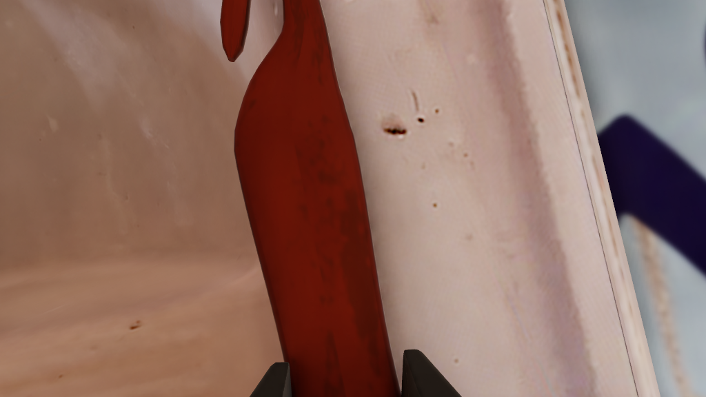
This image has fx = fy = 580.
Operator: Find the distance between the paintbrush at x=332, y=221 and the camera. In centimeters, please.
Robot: roughly 11.7 centimeters
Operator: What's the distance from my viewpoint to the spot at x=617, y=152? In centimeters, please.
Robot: roughly 18.1 centimeters
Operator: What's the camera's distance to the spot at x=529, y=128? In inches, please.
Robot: roughly 5.8 inches
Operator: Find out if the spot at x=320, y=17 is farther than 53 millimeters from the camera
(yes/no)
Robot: yes
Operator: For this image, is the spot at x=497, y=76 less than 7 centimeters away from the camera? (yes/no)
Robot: no
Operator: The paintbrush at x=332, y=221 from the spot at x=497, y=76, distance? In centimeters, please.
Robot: roughly 6.5 centimeters
